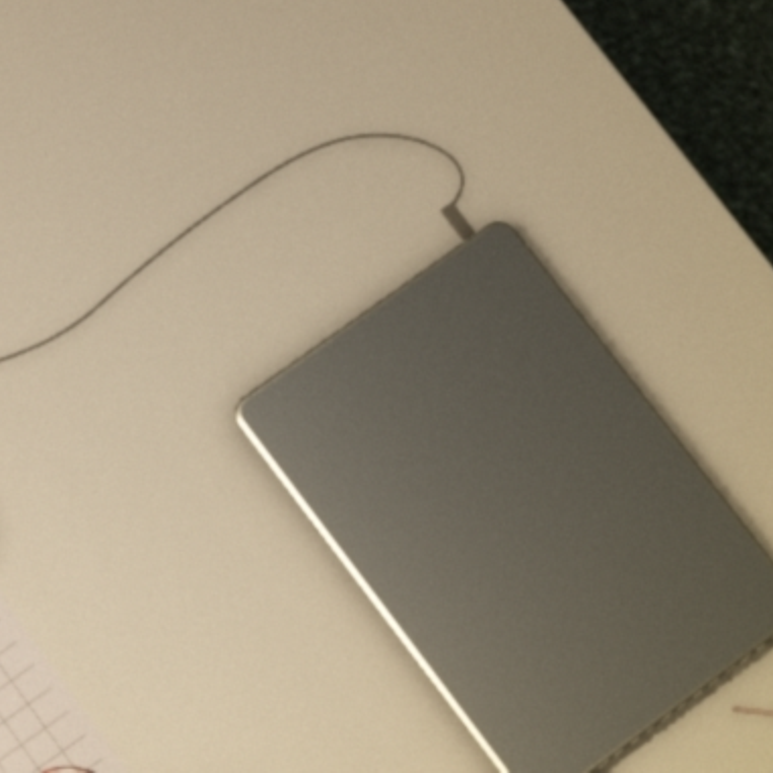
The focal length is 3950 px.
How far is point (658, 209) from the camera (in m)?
2.445
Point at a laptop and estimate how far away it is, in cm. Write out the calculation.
Location: (445, 512)
Edge pixels: (367, 309), (671, 713)
Apparent size = sqrt((671 - 367)**2 + (713 - 309)**2) = 506 px
Physical size ~ 30.3 cm
Depth = focal length * physical size / apparent size = 3950 * 30.3 / 506 = 236.5 cm
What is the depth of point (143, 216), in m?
2.427
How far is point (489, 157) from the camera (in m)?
2.449
